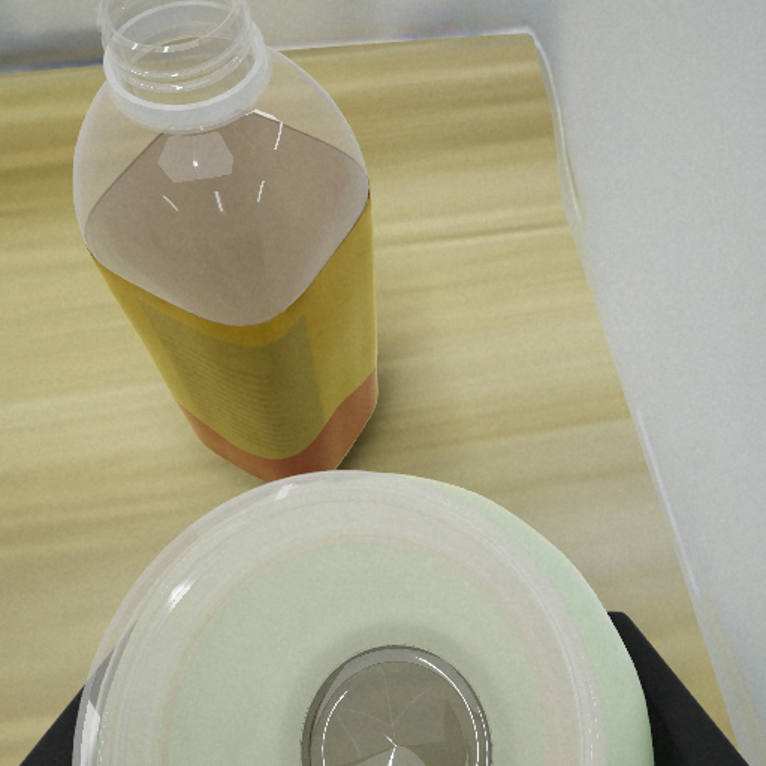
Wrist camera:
**Question:** In which lateral direction, left or right, does the tea bottle at <202, 132> sit relative to the gripper?
**Answer:** left

